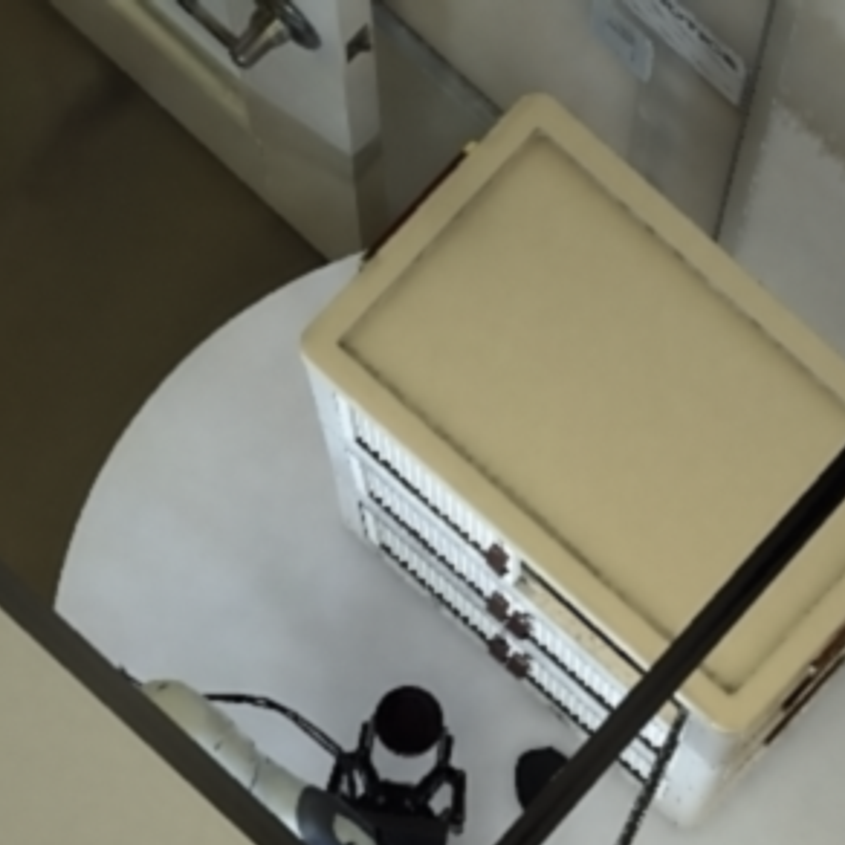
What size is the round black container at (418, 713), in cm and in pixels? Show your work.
True span ≈ 6.6 cm
Edge pixels: (408, 686), (408, 755)
Span in the image = 755 - 686 = 69 px
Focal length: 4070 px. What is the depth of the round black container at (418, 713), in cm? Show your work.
Depth = focal length × true span / span in the image = 4070 × 6.6 / 69 = 389.3 cm
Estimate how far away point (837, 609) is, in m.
3.24
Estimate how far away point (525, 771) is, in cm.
403.0
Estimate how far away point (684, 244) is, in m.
3.27
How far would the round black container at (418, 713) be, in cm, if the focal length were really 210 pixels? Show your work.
Depth = focal length × true span / span in the image = 210 × 6.6 / 69 = 20.1 cm
